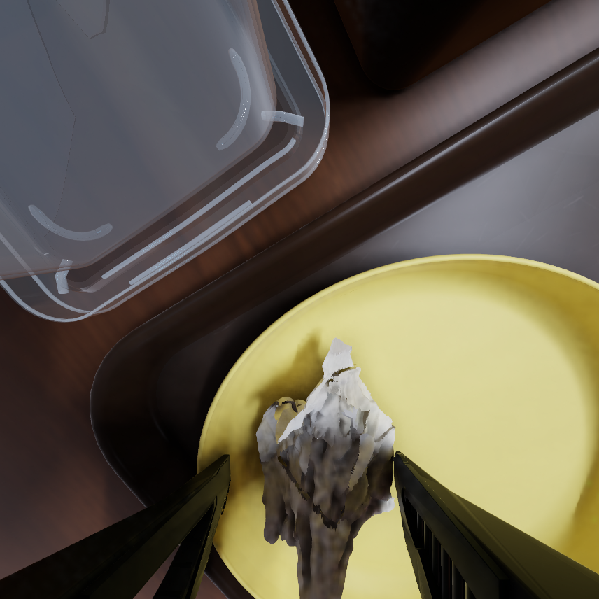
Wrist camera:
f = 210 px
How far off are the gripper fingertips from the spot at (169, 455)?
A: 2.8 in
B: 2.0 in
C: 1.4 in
A
